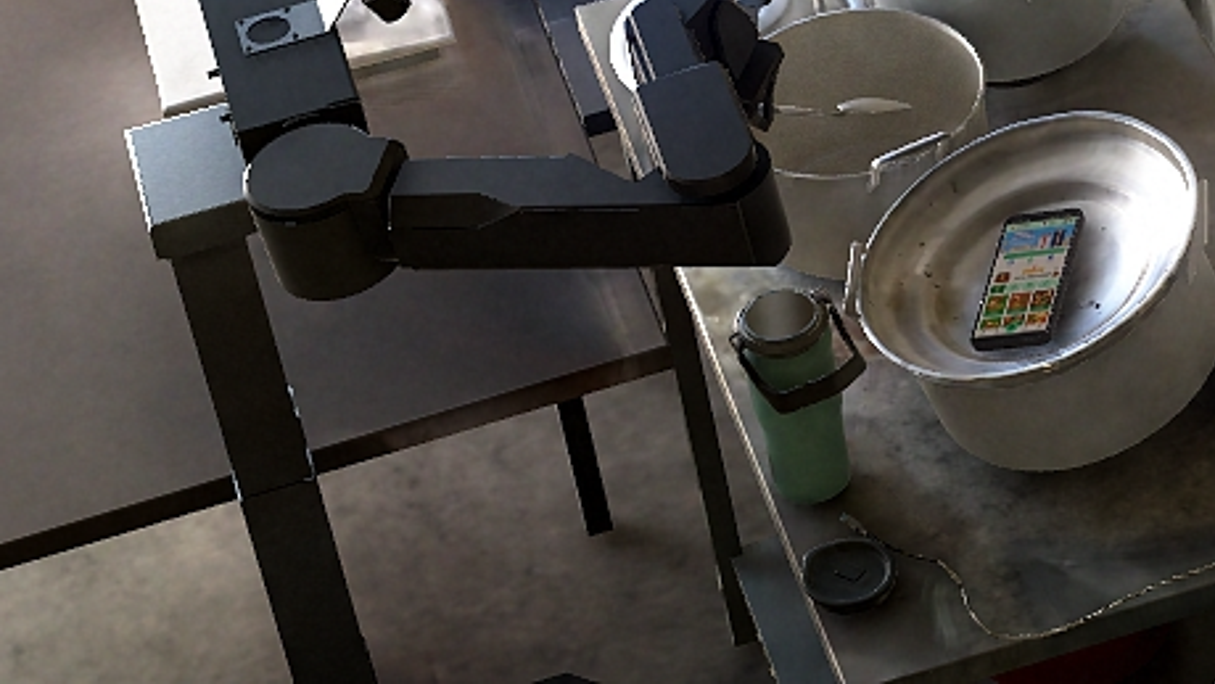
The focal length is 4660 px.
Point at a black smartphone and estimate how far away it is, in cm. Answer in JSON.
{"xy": [1010, 305], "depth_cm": 425.5}
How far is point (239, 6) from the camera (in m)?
4.21
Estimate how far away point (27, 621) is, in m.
5.68
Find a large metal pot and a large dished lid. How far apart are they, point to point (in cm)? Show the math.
Large metal pot: pixel (1118, 384), depth ≈ 418.2 cm
Large dished lid: pixel (923, 320), depth ≈ 428.5 cm
Difference in the image plane ≈ 18.1 cm
Depth difference = 428.5 - 418.2 = 10.3 cm
Distance = √(difference in the image plane² + depth difference²) = √(18.1² + 10.3²) = 20.8 cm
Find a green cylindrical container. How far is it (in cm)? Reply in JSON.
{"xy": [772, 352], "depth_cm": 417.2}
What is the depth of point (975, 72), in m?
4.56
